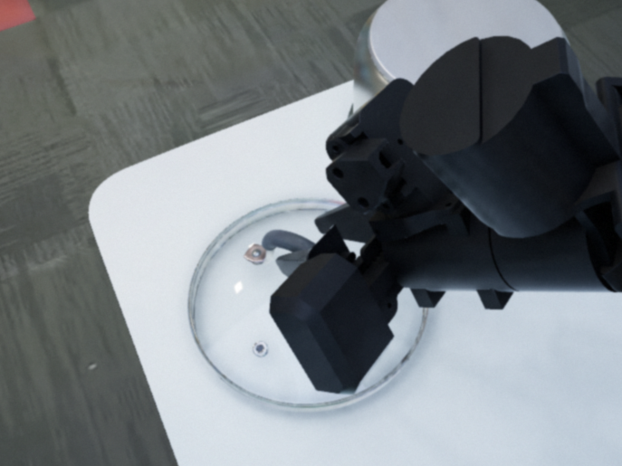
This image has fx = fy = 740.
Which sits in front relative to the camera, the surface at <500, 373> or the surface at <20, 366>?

The surface at <500, 373>.

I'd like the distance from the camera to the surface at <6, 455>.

About 110.6cm.

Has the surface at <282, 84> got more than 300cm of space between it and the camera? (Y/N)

N.

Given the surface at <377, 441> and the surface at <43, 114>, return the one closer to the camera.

The surface at <377, 441>.

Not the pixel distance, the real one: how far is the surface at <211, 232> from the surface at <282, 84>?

About 101.1cm.

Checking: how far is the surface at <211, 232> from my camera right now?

About 56.4cm.

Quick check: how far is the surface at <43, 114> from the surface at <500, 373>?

About 125.8cm.

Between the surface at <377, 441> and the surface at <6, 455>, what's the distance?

About 83.1cm.

